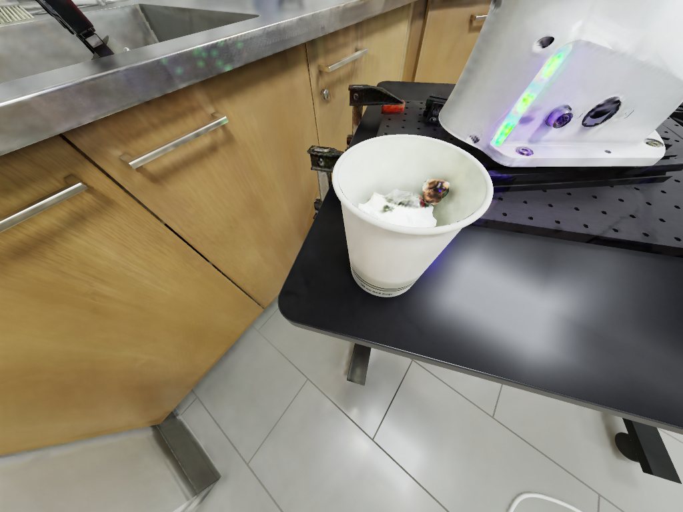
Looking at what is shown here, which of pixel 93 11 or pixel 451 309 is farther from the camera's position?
pixel 93 11

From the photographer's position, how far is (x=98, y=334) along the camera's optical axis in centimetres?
39.1

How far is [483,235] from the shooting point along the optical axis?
0.732 ft

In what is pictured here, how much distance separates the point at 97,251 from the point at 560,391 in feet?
1.978

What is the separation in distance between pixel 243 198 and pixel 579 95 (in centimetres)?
56.3

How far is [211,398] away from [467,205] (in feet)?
3.437

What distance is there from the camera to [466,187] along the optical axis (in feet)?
0.417

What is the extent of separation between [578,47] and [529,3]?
0.170ft

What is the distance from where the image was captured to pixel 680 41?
15.3cm

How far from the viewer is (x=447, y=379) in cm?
77.7

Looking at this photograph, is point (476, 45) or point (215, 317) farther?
point (215, 317)

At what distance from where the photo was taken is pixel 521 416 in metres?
0.709

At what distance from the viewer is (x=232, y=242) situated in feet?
1.791

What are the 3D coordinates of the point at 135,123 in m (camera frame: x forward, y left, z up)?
(0.300, 0.307, 0.198)

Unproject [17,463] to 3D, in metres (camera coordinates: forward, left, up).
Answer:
(0.375, 0.604, -0.387)

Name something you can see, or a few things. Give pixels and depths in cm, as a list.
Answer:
- paper cup [372,253]: 12.6 cm

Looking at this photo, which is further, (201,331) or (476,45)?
(201,331)

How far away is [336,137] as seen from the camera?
67.8 cm
